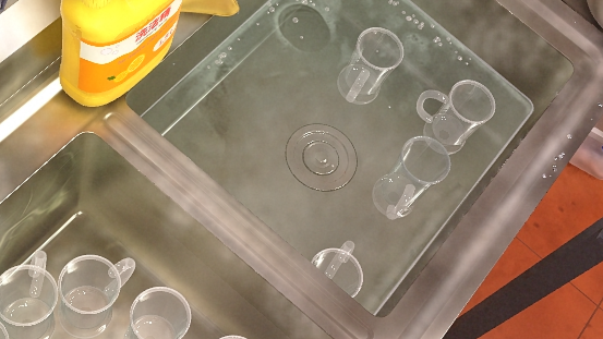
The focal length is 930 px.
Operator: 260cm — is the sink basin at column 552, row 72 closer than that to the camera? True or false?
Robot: True
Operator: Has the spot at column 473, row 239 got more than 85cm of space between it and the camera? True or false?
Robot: True
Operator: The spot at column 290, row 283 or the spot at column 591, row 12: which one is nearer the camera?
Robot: spot at column 290, row 283
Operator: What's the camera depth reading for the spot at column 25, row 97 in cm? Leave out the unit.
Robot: 108.2
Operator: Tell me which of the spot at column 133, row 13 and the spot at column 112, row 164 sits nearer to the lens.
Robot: spot at column 133, row 13
